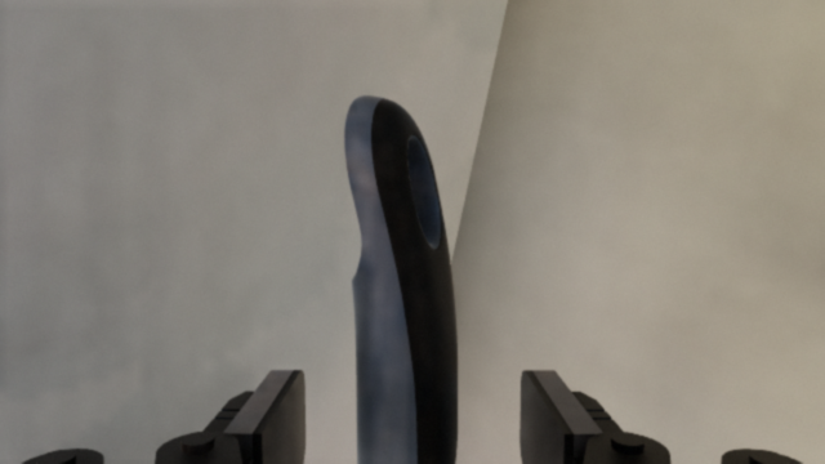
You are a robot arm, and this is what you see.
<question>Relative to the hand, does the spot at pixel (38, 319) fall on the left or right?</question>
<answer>left</answer>
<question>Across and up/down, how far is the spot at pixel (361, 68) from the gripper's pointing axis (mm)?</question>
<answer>left by 21 / up by 97</answer>
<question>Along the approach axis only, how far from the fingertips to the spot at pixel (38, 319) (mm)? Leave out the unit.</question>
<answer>24</answer>
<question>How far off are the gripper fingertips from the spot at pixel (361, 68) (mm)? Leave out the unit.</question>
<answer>161</answer>
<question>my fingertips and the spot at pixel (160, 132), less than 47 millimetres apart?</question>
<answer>no</answer>
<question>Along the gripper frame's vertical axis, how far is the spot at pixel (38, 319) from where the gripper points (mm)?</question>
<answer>up by 17</answer>
